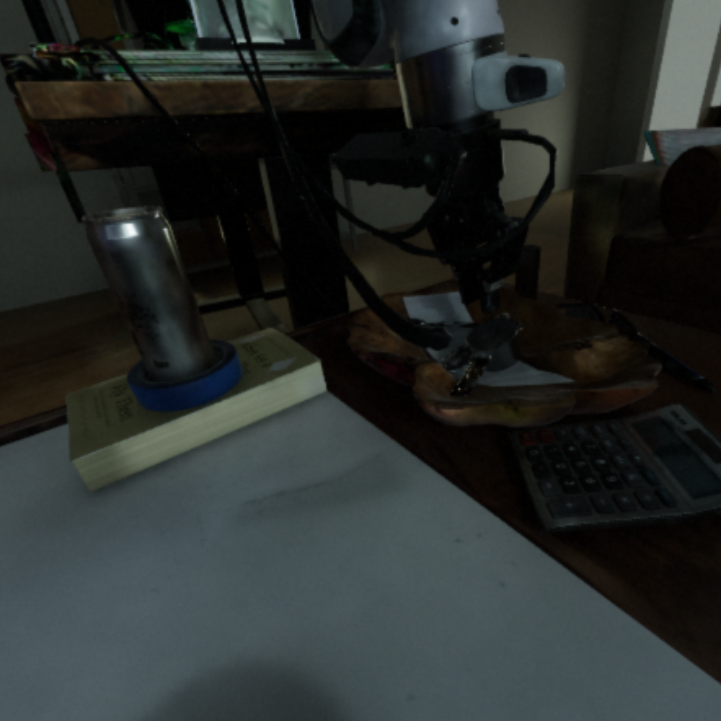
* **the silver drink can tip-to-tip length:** 143 mm.
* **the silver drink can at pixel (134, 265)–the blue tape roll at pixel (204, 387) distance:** 108 mm.
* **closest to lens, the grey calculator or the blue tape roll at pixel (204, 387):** The grey calculator.
